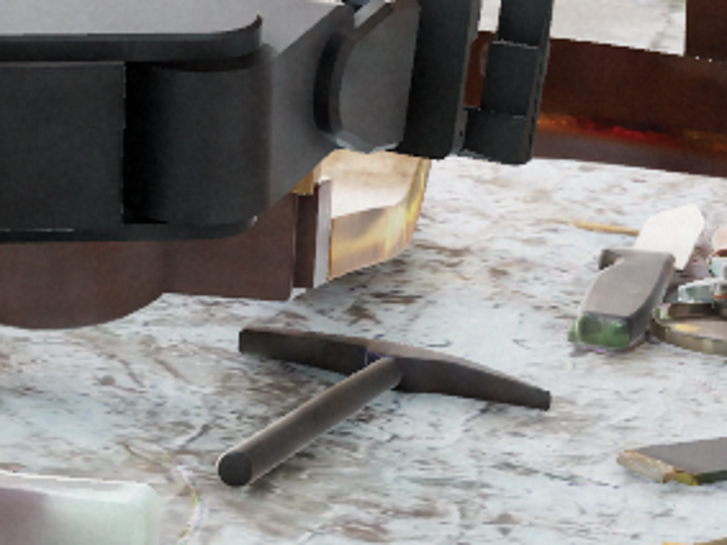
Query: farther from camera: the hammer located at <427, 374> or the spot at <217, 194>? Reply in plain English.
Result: Of the hammer located at <427, 374> and the spot at <217, 194>, the more remote from the camera is the hammer located at <427, 374>.
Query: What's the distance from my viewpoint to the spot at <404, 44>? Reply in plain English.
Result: The spot at <404, 44> has a depth from the camera of 1.78 m.
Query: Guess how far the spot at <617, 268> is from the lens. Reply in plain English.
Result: As far as I can tell, the spot at <617, 268> is 2.34 m from the camera.
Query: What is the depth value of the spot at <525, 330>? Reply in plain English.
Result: The picture puts the spot at <525, 330> at a depth of 2.27 m.
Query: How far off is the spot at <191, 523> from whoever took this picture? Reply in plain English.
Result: The camera sees the spot at <191, 523> at a depth of 1.92 m.
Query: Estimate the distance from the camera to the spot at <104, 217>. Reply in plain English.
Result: Relative to the camera, the spot at <104, 217> sits at a depth of 1.68 m.
